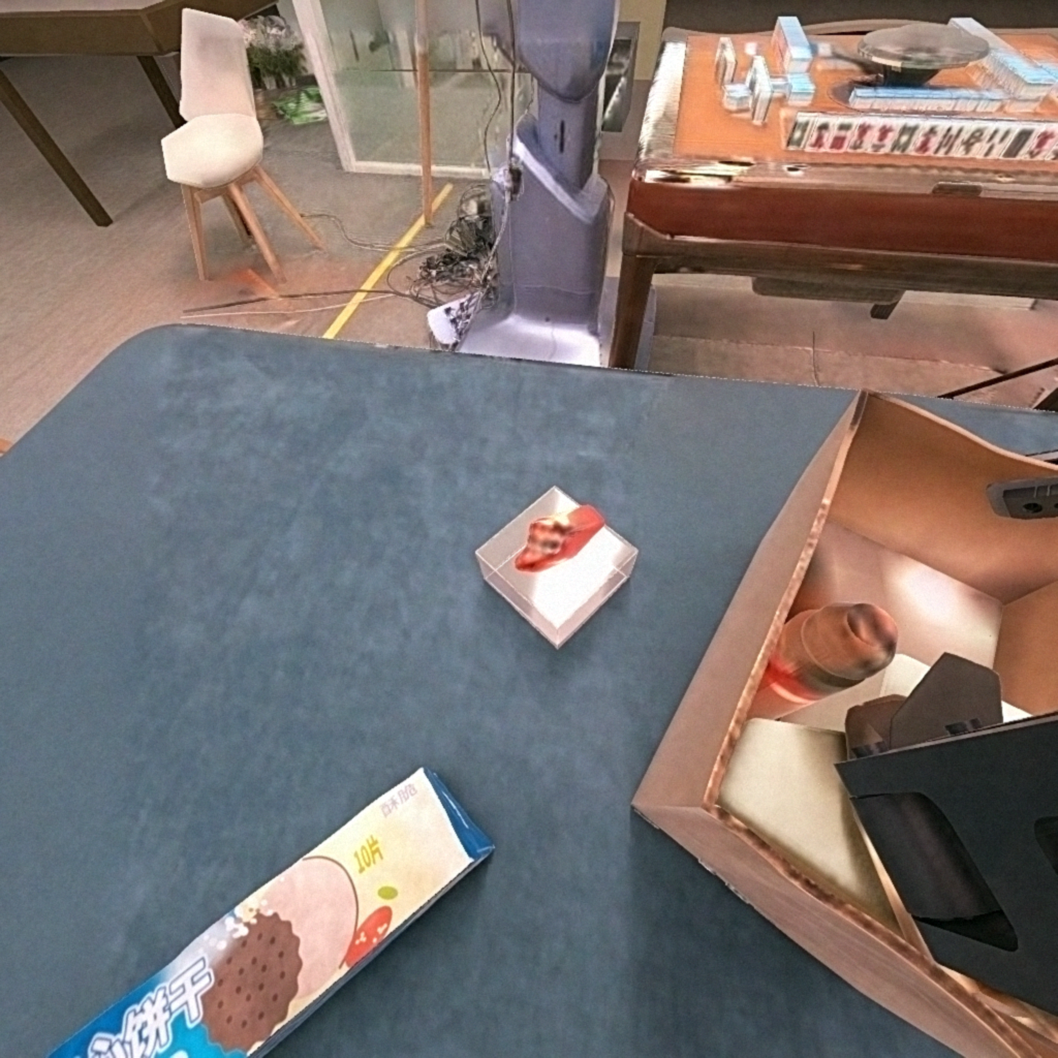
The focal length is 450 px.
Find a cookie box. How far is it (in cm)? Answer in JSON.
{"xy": [372, 904], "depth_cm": 21.1}
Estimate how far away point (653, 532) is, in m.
0.37
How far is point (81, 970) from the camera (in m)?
0.24
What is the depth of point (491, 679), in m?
0.31
